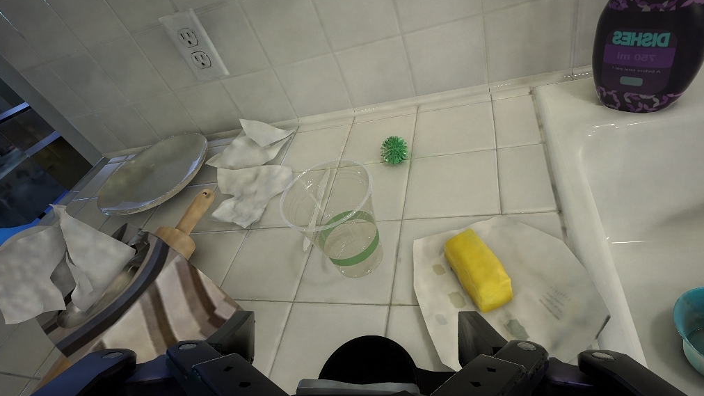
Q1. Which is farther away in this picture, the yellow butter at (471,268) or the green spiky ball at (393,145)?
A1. My answer is the green spiky ball.

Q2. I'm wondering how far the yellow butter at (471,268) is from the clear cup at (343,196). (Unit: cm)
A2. Around 15.3 cm.

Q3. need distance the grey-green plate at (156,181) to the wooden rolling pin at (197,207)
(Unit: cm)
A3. Roughly 22.5 cm in a straight line.

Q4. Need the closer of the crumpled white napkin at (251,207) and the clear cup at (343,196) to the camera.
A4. The clear cup sits closer.

